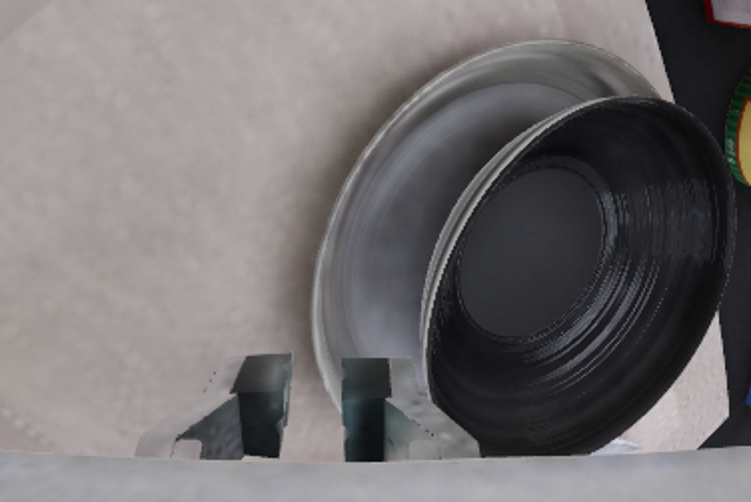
What would it take, sideways and vertically, for the arm to point at the spot at <518, 121>? Answer: right: 6.6 centimetres / up: 4.8 centimetres
In this wrist-cam shot, is the black round container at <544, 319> on the left or the right side of the fingers? Answer: right
